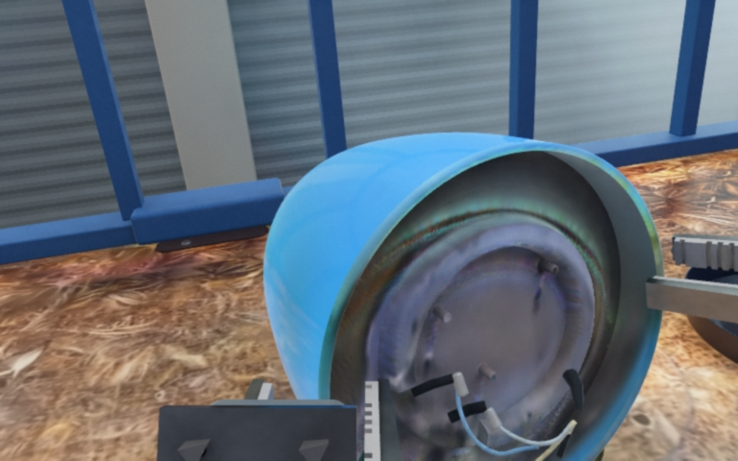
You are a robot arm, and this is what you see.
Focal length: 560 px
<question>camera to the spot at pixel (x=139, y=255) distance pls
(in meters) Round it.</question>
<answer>0.55 meters</answer>
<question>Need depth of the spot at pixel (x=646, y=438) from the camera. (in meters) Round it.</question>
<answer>0.28 meters</answer>
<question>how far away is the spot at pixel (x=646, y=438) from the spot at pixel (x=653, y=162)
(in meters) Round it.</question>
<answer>0.48 meters</answer>
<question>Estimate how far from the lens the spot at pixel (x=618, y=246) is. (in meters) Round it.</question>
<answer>0.25 meters</answer>
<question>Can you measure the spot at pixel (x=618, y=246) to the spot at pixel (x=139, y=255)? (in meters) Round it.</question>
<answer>0.45 meters</answer>
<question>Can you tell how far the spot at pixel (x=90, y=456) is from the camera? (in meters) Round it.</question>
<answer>0.30 meters</answer>
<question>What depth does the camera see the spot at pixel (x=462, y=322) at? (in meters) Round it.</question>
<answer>0.21 meters</answer>
